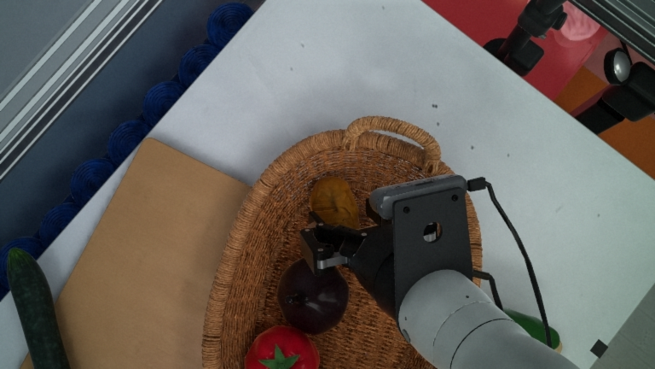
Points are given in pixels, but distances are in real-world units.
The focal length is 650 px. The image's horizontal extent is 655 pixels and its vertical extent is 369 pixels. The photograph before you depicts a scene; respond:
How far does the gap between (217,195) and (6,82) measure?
0.345 metres

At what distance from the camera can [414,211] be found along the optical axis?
0.531m

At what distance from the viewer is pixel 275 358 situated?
70.0 cm

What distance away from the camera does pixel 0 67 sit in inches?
33.50

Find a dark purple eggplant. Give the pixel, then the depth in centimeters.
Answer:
[314,298], 70.7 centimeters

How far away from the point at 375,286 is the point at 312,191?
0.663ft

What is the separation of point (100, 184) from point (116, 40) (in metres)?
0.213

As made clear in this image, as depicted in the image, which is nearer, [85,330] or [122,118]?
[85,330]

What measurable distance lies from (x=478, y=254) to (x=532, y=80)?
382 mm

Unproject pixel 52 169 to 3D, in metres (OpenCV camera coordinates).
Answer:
(-0.492, -0.027, 1.159)

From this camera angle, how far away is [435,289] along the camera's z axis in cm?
53.1

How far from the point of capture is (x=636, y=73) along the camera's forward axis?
0.929m

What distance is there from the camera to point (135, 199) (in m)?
0.808

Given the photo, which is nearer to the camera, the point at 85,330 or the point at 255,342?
the point at 255,342

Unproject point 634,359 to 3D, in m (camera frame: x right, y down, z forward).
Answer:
(0.605, 0.344, 1.276)

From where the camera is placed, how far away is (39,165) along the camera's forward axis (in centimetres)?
111.0

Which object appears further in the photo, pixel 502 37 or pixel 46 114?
pixel 502 37

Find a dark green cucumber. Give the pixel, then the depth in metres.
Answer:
[37,293], 0.759 metres

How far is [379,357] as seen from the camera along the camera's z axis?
0.769 metres
